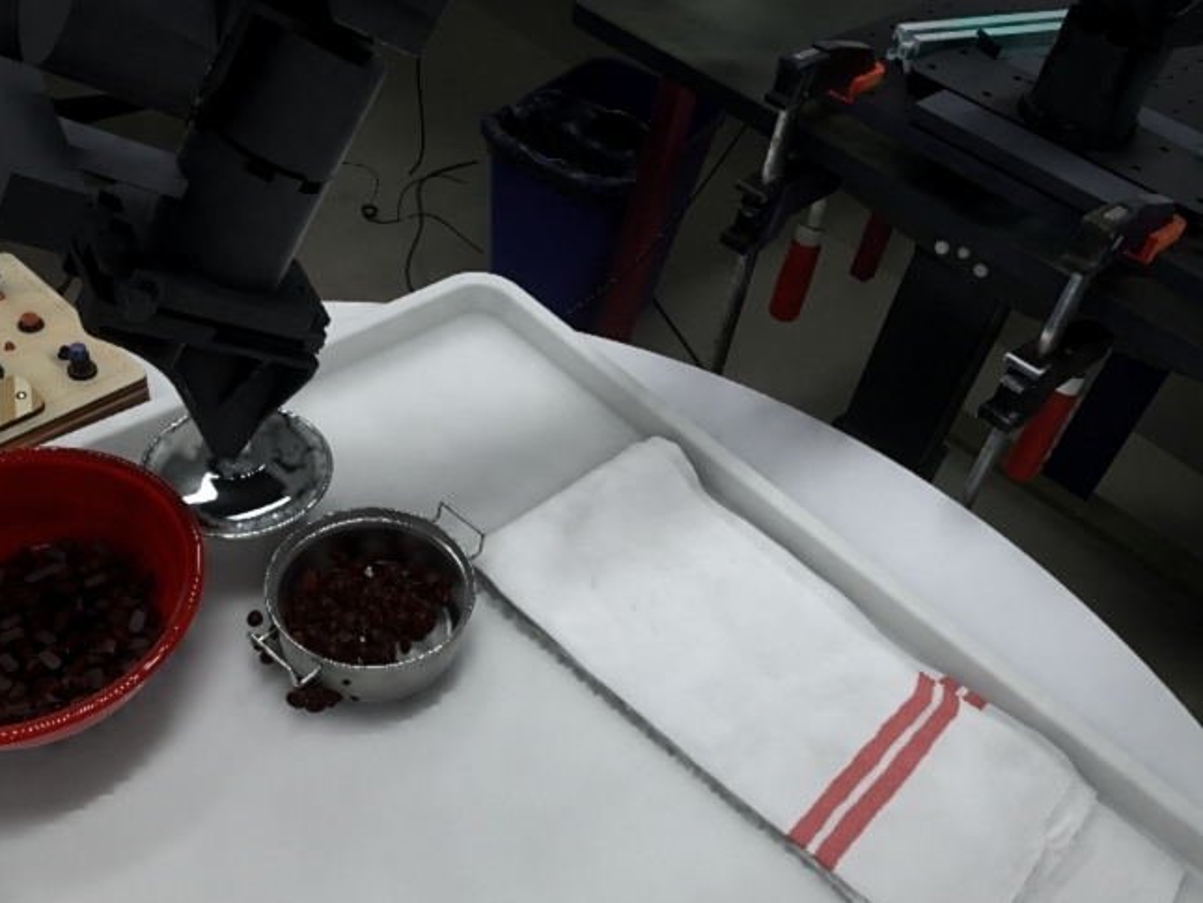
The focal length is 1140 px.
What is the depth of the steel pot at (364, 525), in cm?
54.2
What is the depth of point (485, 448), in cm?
66.6
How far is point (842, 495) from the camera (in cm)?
68.9
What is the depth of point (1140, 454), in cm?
195.6
